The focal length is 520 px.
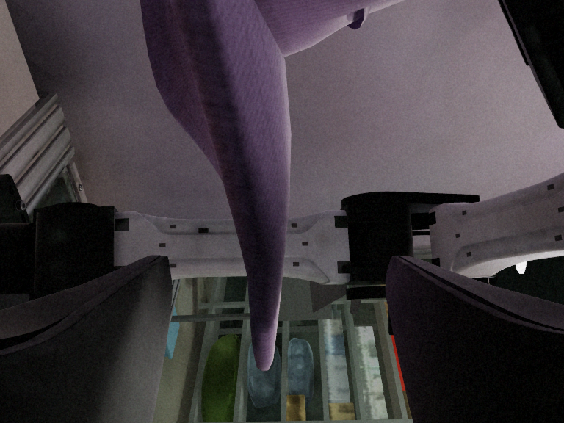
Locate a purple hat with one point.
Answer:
(197, 56)

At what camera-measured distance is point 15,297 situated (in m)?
0.532

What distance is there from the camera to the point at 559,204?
332mm

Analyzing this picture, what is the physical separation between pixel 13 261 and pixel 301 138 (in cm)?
41.1

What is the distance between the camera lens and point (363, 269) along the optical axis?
0.440 metres

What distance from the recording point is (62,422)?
62mm

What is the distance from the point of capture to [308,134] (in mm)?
717

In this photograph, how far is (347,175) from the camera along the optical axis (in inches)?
29.59

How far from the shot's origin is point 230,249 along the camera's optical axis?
16.90 inches

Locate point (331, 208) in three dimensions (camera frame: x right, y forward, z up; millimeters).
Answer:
(74, 783, 5)

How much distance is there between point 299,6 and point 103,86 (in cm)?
66.3

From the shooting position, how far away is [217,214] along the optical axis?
31.23 inches

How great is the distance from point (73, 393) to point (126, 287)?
0.93 inches

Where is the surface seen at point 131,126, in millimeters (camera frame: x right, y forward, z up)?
(-207, 714, 117)

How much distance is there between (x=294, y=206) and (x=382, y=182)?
0.132 meters

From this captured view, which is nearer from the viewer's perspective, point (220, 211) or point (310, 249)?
point (310, 249)

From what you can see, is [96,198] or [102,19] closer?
[102,19]

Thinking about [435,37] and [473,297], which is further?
[435,37]
